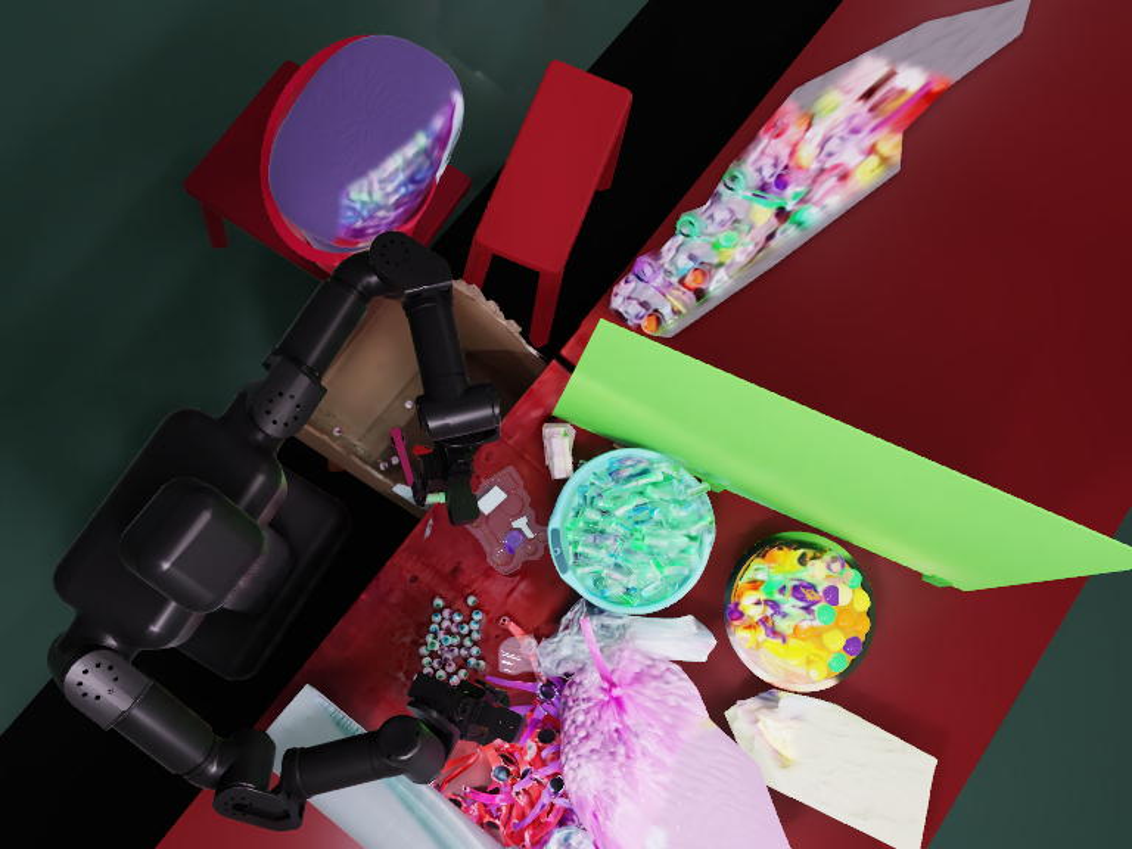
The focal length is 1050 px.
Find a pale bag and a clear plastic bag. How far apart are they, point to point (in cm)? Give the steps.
Pale bag: at (798, 743), depth: about 189.9 cm
Clear plastic bag: at (658, 641), depth: about 188.9 cm
Difference across the image: about 31.4 cm
Depth difference = 189.9 - 188.9 = 1.0 cm
Total distance = sqrt(difference across the image^2 + depth difference^2) = sqrt(31.4^2 + 1.0^2) = 31.4 cm
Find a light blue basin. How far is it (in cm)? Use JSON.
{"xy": [575, 584], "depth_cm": 193.5}
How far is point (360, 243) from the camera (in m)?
2.239
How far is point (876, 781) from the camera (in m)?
1.897
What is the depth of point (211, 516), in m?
1.391
